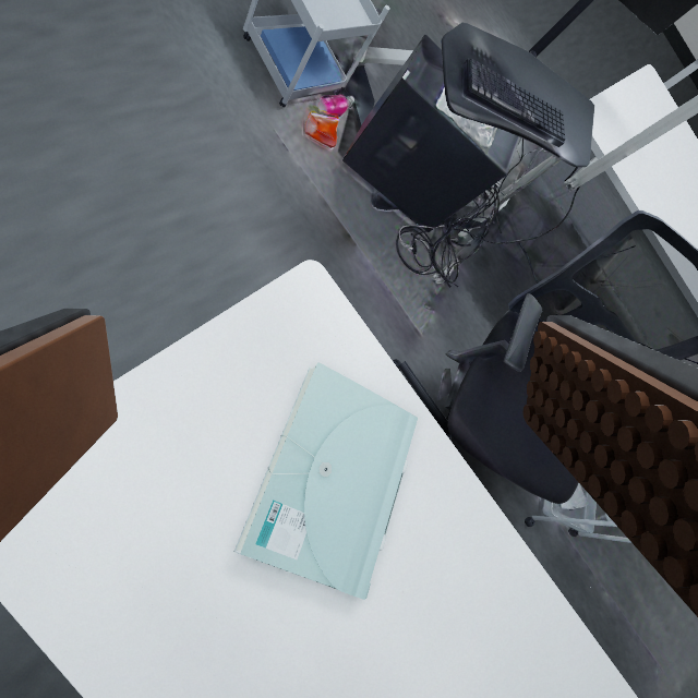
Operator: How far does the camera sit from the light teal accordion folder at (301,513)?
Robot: 77.7 cm
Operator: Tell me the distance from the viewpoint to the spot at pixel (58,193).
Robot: 150.4 cm
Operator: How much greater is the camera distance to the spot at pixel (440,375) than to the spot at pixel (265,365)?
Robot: 118.4 cm
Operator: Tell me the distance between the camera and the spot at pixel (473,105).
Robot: 131.0 cm
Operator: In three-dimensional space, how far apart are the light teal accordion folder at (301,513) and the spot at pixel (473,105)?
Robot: 116.6 cm
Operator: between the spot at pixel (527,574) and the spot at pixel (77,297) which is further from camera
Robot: The spot at pixel (77,297)
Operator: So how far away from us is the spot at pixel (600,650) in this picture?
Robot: 104.1 cm
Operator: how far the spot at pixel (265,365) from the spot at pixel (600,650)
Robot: 96.8 cm
